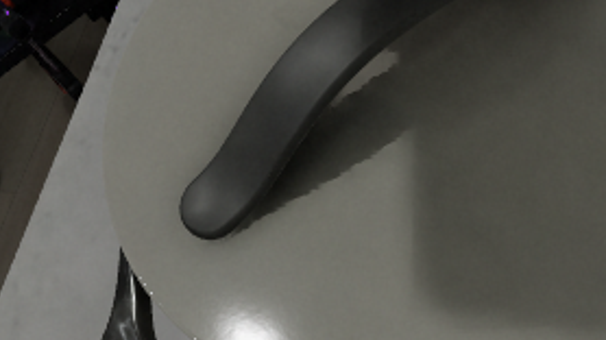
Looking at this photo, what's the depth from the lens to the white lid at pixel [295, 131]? approx. 173 mm
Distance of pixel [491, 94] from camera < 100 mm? no
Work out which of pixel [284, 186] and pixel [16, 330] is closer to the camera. pixel [284, 186]
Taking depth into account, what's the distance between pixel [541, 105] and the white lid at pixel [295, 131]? approx. 67 mm
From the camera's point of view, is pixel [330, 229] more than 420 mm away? no
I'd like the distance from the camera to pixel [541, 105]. approx. 182 mm
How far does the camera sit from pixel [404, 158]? approx. 185 mm
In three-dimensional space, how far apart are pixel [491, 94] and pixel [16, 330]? approx. 271 mm
